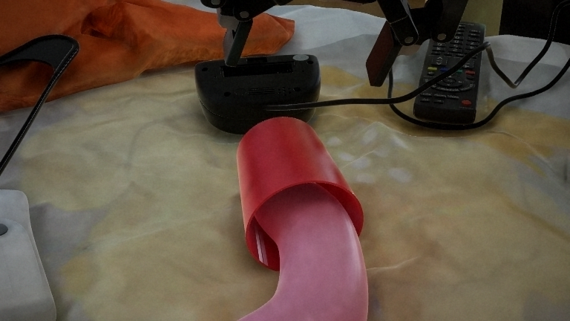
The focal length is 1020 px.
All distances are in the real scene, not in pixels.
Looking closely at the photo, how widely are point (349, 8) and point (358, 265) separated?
4.382 feet

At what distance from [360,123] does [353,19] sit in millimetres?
212

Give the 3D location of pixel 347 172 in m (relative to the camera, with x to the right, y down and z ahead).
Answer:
(0.045, 0.008, 0.738)

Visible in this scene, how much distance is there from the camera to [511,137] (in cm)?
78.4

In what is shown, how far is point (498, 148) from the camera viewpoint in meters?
0.764

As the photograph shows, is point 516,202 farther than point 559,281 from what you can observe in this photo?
Yes

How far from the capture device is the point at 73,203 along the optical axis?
0.704 metres

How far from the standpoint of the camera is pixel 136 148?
0.769m

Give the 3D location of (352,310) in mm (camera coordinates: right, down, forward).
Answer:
(37, 82, 561)

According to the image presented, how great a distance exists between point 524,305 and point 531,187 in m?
0.137

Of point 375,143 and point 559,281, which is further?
point 375,143

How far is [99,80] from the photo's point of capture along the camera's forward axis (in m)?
0.847

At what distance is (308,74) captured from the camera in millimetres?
810

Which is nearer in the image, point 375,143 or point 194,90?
point 375,143

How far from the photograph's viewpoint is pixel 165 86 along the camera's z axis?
0.863 meters

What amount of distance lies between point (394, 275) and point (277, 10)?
0.462m

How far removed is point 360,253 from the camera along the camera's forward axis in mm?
608
